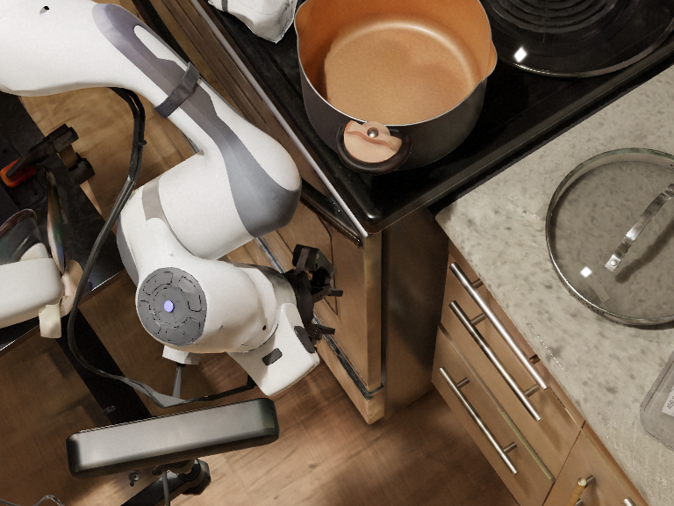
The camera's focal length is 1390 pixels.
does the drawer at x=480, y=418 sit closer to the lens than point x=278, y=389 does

No

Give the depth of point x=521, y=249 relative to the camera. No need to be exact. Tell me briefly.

Maybe 1.7 meters.

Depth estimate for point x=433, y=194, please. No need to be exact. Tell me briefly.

Depth: 1.7 meters.

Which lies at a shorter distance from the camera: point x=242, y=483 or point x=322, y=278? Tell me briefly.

Point x=322, y=278 is in front.

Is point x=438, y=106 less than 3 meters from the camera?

Yes

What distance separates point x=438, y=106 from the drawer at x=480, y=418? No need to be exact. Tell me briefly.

Straight line: 0.6 meters.

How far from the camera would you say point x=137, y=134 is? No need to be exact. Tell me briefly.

Depth: 1.3 meters.

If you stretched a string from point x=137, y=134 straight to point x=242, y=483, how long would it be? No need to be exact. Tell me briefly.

It comes to 1.3 meters.

